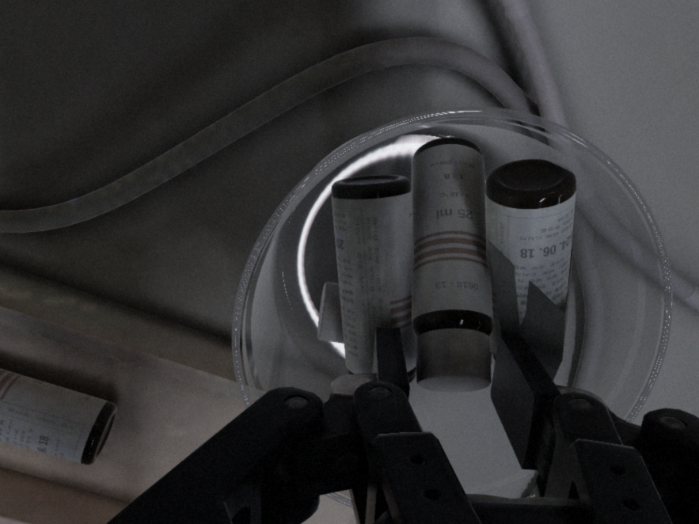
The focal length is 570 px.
By how much should the gripper move forward to bring its tips level with pixel (213,165)? Give it in centimeters. Answer in JSON. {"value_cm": 4.4}
Alignment to pixel (299,67), two components please: lateral and vertical. Give it in centimeters. Answer in JSON. Positive means left and up. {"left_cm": 4.6, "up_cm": 8.4}
Could you tell me the side and height adjustment to line the gripper up with pixel (213,165)? Give it in centimeters. Answer in JSON. Count left and up as positive. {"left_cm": 7.7, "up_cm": 5.3}
Alignment to pixel (632,51), two components please: lateral and vertical. Give it in centimeters. Answer in JSON. Count left and up as positive. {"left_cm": -6.7, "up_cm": 8.9}
If the gripper moves 9 centimetres in the direction it points, is it still short of pixel (299,67), or not? Answer in JSON. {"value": false}
How deep is pixel (632,51) relative to the fingertips, in the gripper's pointing direction? Give it in centimeters. Answer in JSON. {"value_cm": 5.3}
